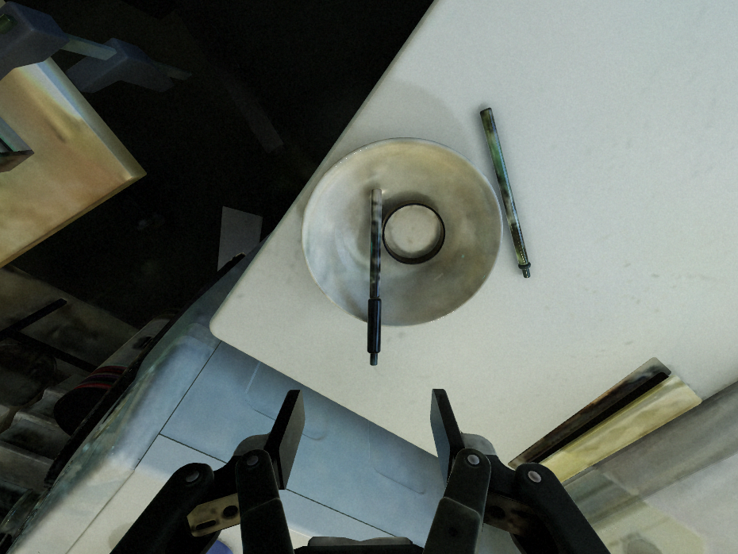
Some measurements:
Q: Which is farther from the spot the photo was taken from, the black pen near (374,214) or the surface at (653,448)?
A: The surface at (653,448)
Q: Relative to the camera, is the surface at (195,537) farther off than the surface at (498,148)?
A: No
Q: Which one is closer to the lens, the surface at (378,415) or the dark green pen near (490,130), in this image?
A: The dark green pen near (490,130)
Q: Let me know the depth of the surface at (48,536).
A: 31.8 centimetres
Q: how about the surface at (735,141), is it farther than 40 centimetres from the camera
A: No
